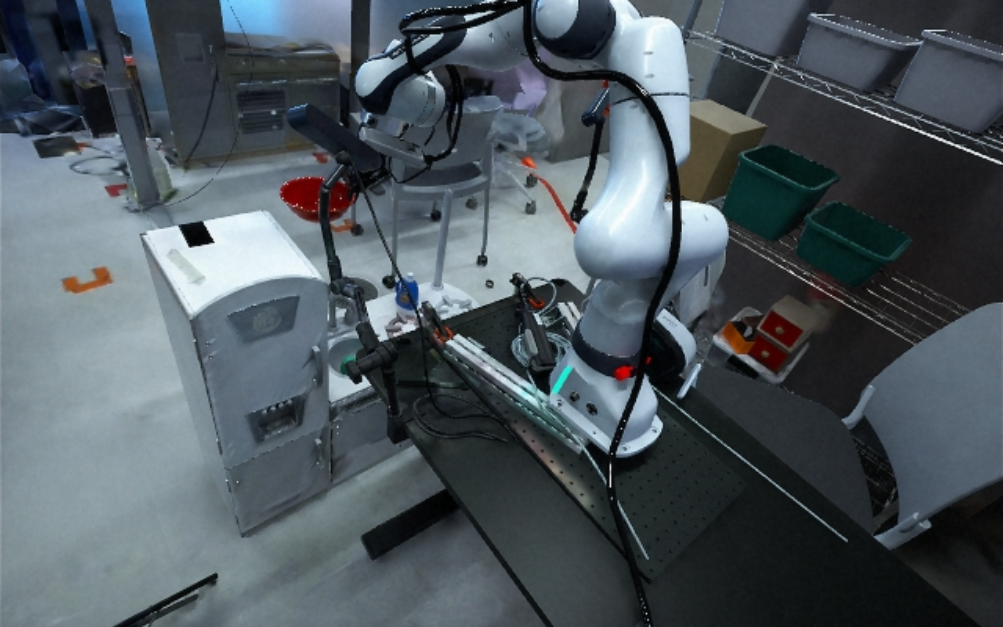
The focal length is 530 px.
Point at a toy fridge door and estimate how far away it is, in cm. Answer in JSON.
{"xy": [243, 342], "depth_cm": 101.5}
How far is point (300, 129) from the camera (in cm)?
74.7
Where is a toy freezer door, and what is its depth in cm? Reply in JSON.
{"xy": [270, 492], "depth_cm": 137.8}
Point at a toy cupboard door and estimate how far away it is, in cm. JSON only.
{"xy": [369, 431], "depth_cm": 151.3}
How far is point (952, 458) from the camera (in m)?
1.163
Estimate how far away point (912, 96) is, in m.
1.361
